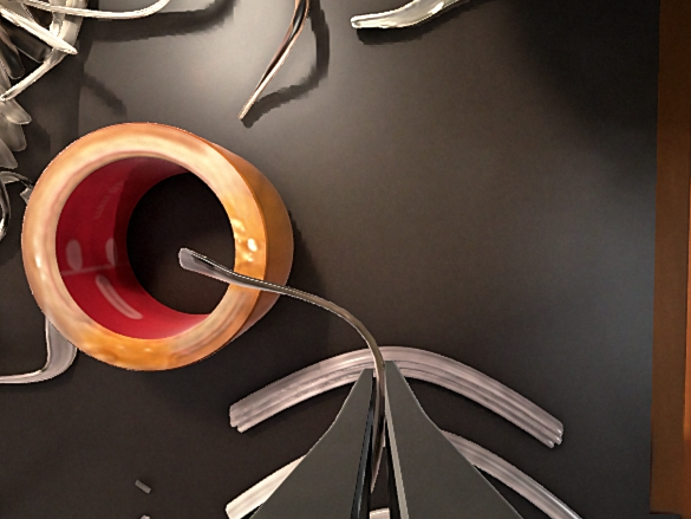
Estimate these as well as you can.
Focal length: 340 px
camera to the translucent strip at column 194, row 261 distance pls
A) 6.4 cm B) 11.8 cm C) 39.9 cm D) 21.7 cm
B)
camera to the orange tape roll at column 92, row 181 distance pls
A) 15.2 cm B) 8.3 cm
A)
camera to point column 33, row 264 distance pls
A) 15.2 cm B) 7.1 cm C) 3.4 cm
A)
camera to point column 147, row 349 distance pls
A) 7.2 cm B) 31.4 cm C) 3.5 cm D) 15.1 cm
D)
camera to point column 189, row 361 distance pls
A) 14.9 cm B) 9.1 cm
A)
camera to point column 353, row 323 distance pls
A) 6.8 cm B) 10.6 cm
B)
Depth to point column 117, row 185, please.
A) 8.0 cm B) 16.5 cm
B)
